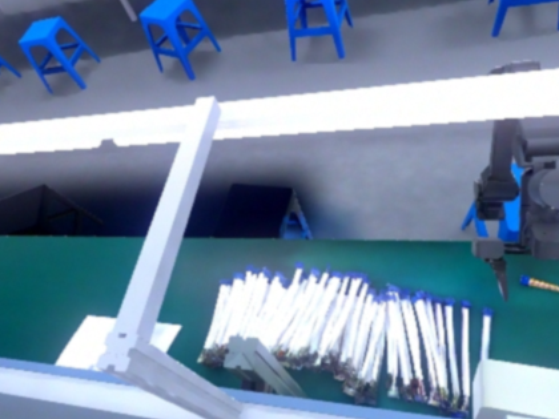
[request] What depth would a depth sensor at the camera report for pixel (372, 198)? Use a full sentence.
[reply] The scene depth at pixel (372, 198) is 211.8 cm.
[request] How far does the camera sit from the sleeved assembly at (427, 347)? Use a full sentence.
[reply] The range from the camera to the sleeved assembly at (427, 347) is 94.7 cm.
[request] What's the camera's distance to pixel (419, 85)? Use a full sentence.
[reply] The camera is separated from pixel (419, 85) by 46.7 cm.
